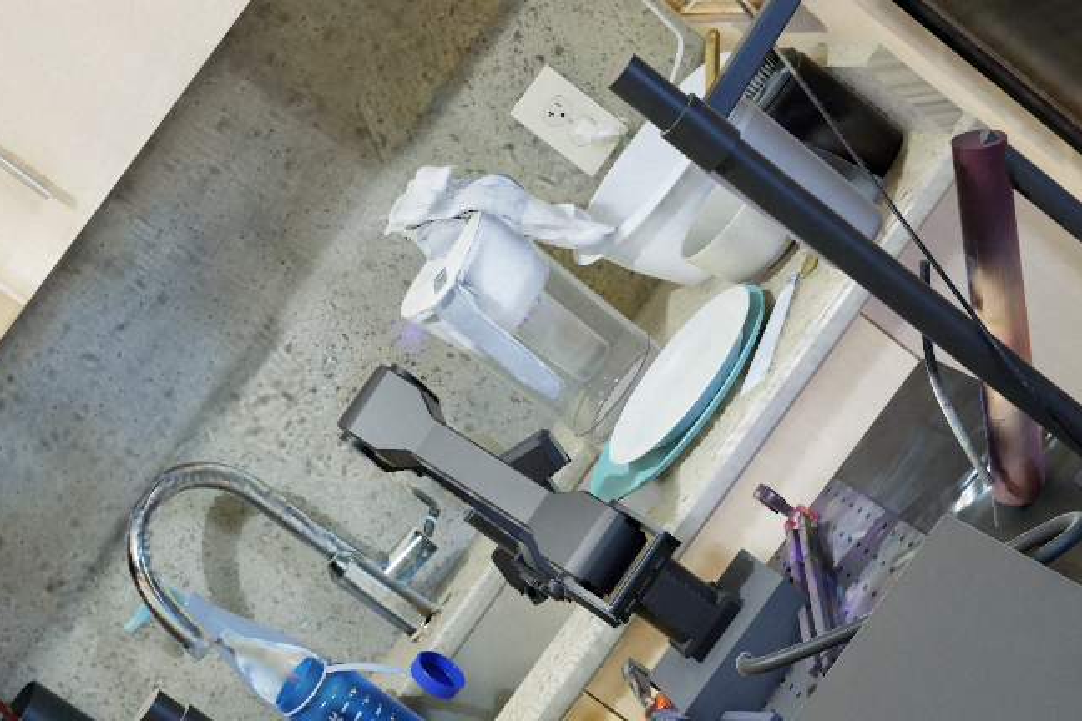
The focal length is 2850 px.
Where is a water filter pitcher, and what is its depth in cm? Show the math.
Pixel: (540, 346)
Edge pixels: (504, 381), (575, 277)
Apparent size = √((575 − 504)² + (381 − 277)²) = 126 px
Physical size ≈ 13.7 cm
Distance from the camera = focal length × physical size ÷ apparent size = 2850 × 13.7 ÷ 126 = 309.9 cm
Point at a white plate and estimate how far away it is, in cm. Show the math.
Pixel: (695, 346)
Edge pixels: (618, 465), (748, 292)
Apparent size = √((748 − 618)² + (465 − 292)²) = 216 px
Physical size ≈ 21.8 cm
Distance from the camera = focal length × physical size ÷ apparent size = 2850 × 21.8 ÷ 216 = 287.6 cm
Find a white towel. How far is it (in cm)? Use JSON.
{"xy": [429, 201], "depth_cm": 301.9}
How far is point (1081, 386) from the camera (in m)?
2.82
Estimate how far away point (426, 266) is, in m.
3.13
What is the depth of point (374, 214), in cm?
324.7
